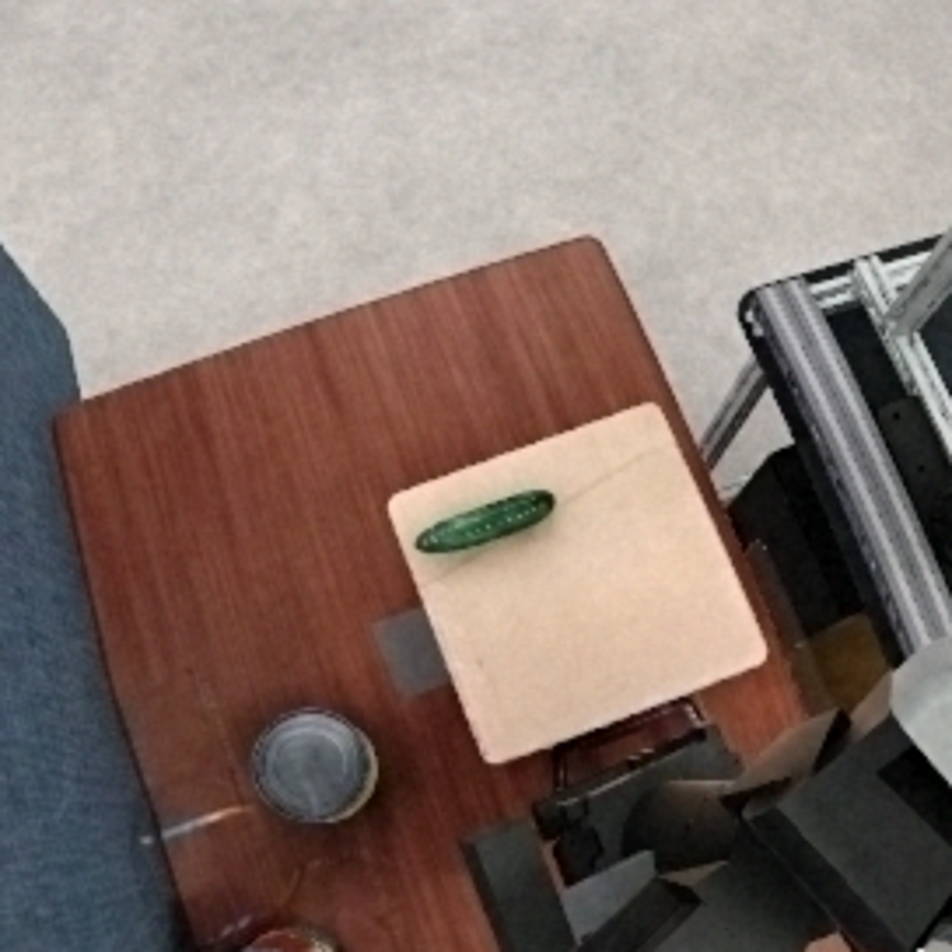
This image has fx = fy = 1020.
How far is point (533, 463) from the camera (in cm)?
53.6
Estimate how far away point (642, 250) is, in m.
1.455
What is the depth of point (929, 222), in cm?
145.8
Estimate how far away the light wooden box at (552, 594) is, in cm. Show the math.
Actual span ≈ 15.1 cm
Edges: (499, 455), (604, 727)
Span in the image = √((604 - 499)² + (727 - 455)²) = 292 px
Depth = focal length × actual span / span in the image = 1020 × 15.1 / 292 = 52.7 cm
